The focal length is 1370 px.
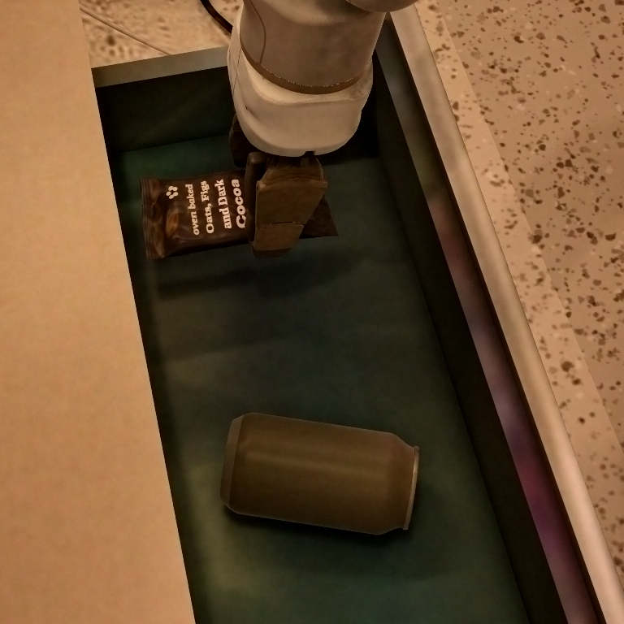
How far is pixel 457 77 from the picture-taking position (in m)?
1.894

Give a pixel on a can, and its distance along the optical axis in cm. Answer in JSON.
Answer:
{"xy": [370, 482], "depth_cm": 85.3}

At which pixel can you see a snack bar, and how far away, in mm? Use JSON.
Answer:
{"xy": [192, 213], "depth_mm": 922}

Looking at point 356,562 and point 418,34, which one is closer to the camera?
point 356,562

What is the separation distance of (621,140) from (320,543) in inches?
43.73

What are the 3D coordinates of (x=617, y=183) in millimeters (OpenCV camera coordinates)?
(407, -171, 1823)

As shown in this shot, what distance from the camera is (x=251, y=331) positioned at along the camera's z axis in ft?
3.184

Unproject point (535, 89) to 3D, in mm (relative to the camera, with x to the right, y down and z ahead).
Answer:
(308, -307, 1890)

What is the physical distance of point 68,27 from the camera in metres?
0.815

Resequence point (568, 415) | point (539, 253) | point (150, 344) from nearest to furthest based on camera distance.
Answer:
point (150, 344) < point (568, 415) < point (539, 253)

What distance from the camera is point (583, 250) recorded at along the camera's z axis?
1.771m

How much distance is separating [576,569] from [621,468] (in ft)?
2.774

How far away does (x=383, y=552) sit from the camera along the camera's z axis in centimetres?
89.8

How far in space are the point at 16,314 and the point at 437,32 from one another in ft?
4.305

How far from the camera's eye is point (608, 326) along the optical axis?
67.71 inches

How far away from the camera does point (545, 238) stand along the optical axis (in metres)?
1.777

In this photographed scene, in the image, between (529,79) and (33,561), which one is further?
(529,79)

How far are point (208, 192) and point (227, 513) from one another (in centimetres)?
21.6

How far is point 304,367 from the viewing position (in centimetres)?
95.9
